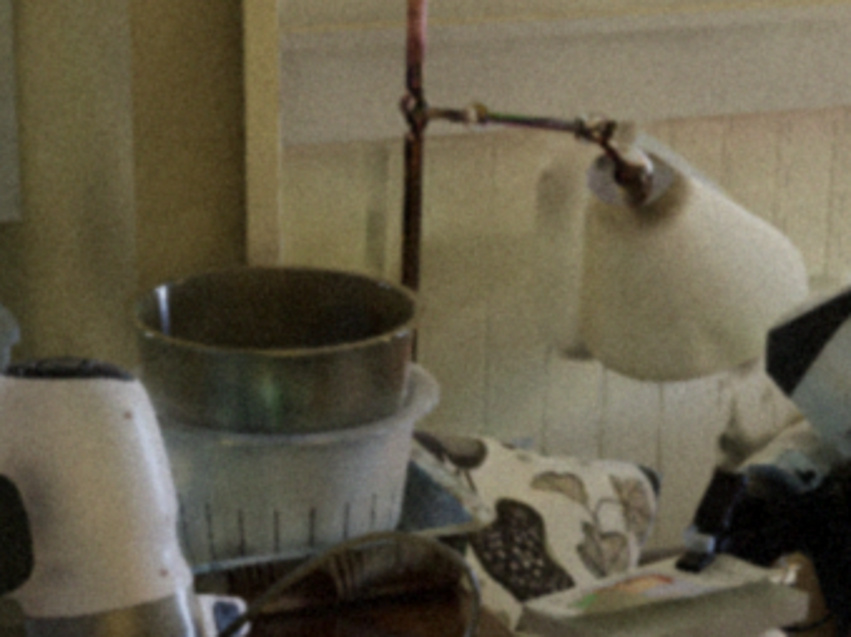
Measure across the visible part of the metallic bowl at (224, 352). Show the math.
Actual size ≈ 21.4 cm
Edge pixels: (140, 349), (411, 349)
Apparent size = 411 - 140 = 271 px
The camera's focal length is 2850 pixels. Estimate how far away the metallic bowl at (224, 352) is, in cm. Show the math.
Distance from the camera = focal length · actual size / apparent size = 2850 · 21.4 / 271 = 225.1 cm
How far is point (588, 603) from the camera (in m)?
2.245
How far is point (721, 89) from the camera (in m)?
3.501
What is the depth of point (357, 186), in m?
3.338
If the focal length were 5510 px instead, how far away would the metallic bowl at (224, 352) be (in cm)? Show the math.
Distance from the camera = focal length · actual size / apparent size = 5510 · 21.4 / 271 = 435.1 cm
